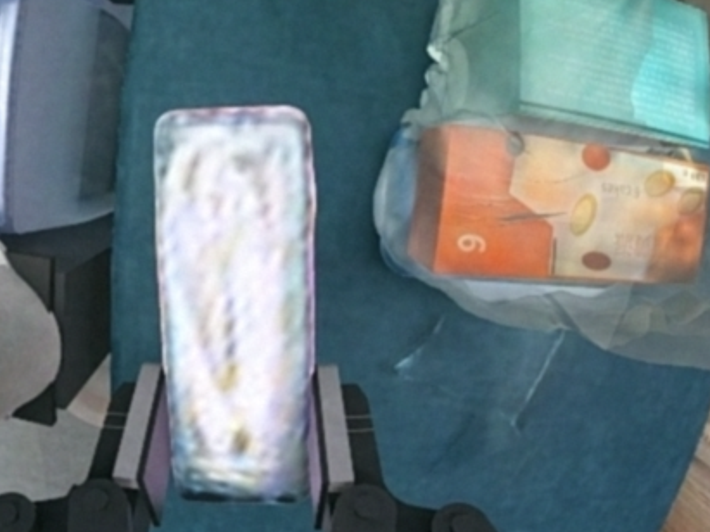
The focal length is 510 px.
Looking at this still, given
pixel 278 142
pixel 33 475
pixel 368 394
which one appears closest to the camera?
pixel 278 142

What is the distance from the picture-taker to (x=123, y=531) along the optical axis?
77mm

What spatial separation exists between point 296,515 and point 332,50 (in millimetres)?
445

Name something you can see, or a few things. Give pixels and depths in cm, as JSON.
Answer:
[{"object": "white rectangular box", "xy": [251, 375], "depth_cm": 11.5}]

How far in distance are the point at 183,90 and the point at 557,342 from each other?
41.8cm

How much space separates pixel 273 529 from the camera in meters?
0.479

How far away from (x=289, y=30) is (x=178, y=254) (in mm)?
330

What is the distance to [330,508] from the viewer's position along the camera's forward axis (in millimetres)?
94

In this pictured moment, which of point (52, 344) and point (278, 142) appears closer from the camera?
point (278, 142)

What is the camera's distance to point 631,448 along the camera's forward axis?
536 mm

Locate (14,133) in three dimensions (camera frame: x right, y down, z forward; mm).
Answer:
(-332, -130, 404)

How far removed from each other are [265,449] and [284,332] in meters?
0.033

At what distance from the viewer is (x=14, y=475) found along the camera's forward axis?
3.921 ft

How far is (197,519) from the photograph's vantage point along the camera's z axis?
0.464 metres

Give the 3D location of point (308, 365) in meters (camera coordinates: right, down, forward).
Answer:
(-0.011, 0.024, 0.118)

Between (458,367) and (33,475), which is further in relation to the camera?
(33,475)

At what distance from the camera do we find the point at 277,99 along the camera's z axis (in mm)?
387

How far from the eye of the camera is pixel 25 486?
1208mm
